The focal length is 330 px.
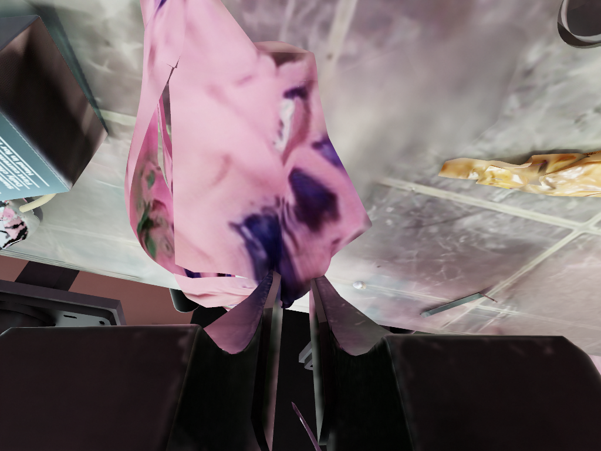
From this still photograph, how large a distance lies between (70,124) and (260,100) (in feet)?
0.432

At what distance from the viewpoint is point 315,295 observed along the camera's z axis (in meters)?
0.107

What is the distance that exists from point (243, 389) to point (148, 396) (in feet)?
0.129

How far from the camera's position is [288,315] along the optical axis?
34.12 inches

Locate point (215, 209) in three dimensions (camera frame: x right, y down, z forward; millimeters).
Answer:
(-33, -6, 127)

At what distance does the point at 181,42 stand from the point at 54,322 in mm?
439

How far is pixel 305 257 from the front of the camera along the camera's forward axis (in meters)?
0.132

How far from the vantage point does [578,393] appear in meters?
0.030

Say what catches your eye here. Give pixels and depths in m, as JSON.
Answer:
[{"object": "metal bracket strip", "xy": [468, 299], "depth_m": 0.356}, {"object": "pink printed rag", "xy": [226, 202], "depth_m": 0.127}, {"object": "crumpled golden-brown wad", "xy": [577, 174], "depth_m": 0.215}]

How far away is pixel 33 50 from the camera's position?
0.514 feet

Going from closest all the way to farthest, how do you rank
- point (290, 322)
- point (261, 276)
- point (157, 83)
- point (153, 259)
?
1. point (157, 83)
2. point (261, 276)
3. point (153, 259)
4. point (290, 322)

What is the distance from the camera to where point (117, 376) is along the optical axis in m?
0.030

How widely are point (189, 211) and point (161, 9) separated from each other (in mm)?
73

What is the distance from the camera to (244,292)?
6.47 inches

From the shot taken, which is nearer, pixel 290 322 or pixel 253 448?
pixel 253 448

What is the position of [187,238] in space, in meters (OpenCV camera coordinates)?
(-0.045, 0.005, 0.130)

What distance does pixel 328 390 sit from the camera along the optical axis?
78 millimetres

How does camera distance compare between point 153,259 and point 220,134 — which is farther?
point 153,259
